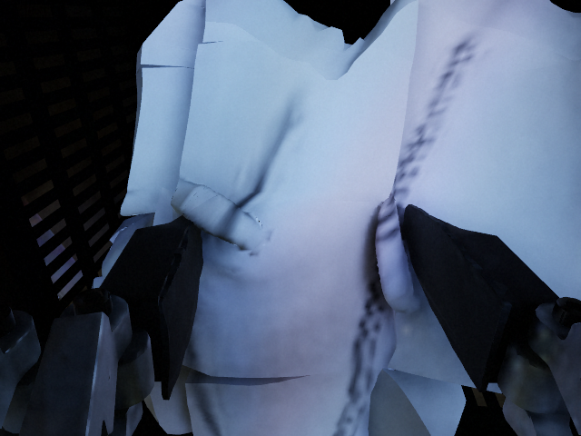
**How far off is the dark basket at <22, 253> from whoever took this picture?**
Approximately 19 cm.

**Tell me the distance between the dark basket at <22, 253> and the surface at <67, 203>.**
4 cm

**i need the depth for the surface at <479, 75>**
15 cm or so.

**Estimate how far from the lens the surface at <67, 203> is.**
Somewhere near 22 cm.

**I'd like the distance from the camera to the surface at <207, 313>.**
Maybe 13 cm.

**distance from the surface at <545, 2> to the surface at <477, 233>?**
Around 11 cm.

